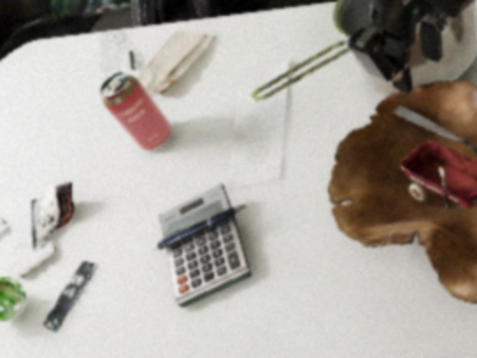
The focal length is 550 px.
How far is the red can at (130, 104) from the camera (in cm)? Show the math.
Actual size: about 13.1 cm
Edge pixels: (108, 78), (164, 143)
Size in pixels = sqrt((164 - 108)^2 + (143 - 78)^2) = 86 px
Depth = focal length * actual size / size in pixels = 550 * 13.1 / 86 = 83.8 cm
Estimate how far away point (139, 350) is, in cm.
66.8
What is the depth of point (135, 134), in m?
0.86
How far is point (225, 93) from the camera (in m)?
0.90
